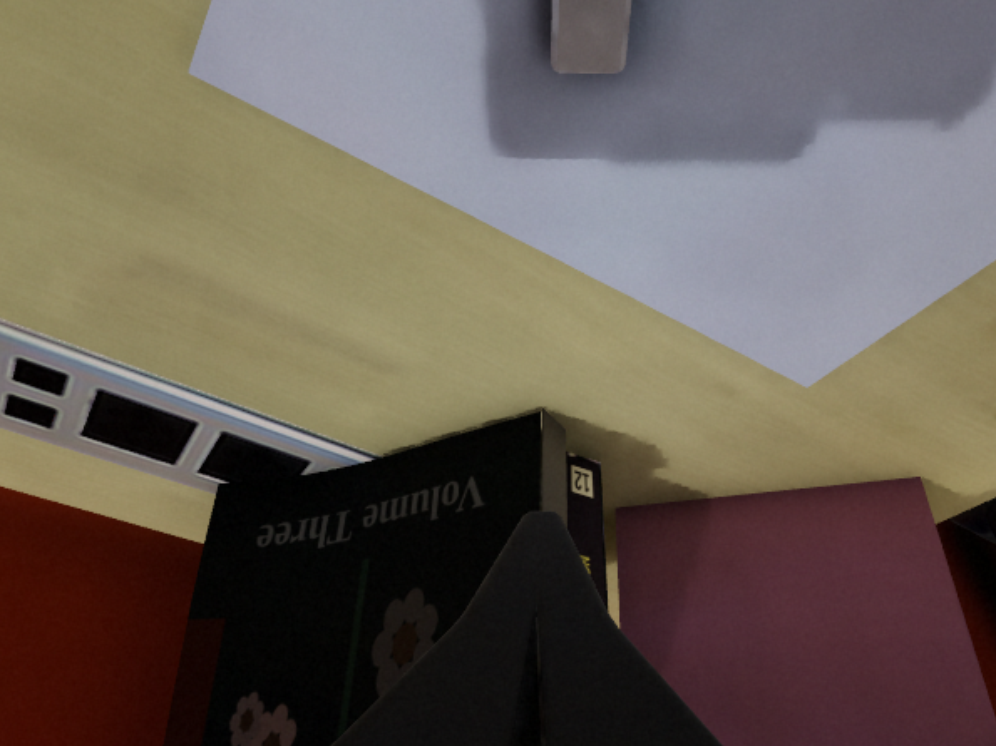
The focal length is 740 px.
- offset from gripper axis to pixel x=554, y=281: Right by 2 millimeters; down by 12 millimeters.
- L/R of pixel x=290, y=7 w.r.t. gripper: Left.
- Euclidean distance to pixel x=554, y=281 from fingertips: 131 millimeters.
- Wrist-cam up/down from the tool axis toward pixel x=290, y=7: Up.
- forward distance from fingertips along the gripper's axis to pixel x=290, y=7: 98 millimeters.
